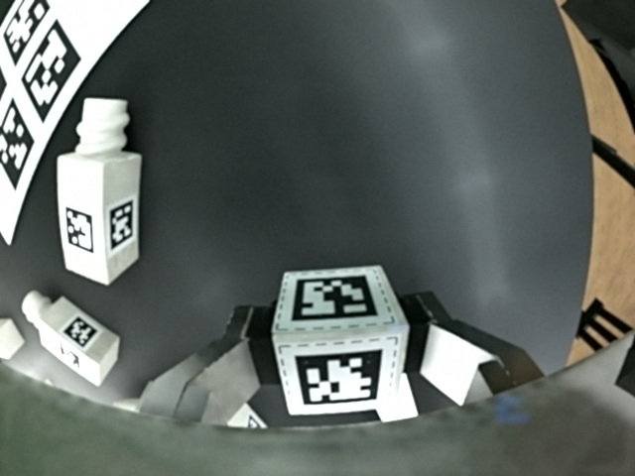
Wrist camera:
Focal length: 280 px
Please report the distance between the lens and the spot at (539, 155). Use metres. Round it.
Roughly 0.11 metres.

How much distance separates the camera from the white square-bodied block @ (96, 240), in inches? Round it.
About 4 inches from the camera.

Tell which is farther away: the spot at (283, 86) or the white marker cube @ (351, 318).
The spot at (283, 86) is the more distant one.

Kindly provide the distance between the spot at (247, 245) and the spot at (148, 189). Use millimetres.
About 57 millimetres apart.

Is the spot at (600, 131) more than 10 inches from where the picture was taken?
yes

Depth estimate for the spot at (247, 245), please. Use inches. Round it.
Approximately 5 inches.

